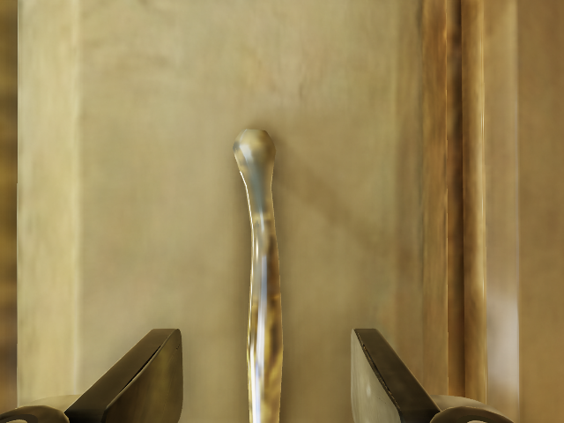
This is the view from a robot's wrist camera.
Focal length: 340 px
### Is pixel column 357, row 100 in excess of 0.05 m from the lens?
Yes

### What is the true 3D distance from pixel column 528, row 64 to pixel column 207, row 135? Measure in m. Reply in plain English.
The direct distance between pixel column 528, row 64 and pixel column 207, row 135 works out to 0.132 m.

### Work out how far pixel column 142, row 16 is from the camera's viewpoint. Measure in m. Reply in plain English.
From the viewpoint of this photo, pixel column 142, row 16 is 0.103 m away.

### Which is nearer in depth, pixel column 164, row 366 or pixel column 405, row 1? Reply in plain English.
In the depth comparison of pixel column 164, row 366 and pixel column 405, row 1, the closer one is pixel column 164, row 366.

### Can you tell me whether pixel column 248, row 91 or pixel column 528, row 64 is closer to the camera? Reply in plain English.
Comparing pixel column 248, row 91 and pixel column 528, row 64, the smaller distance from the camera belongs to pixel column 248, row 91.

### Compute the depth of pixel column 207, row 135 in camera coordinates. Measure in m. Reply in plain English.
Pixel column 207, row 135 is at a depth of 0.108 m.

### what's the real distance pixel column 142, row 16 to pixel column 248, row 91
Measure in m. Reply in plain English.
Measured in 3D, the distance from pixel column 142, row 16 to pixel column 248, row 91 is 0.038 m.

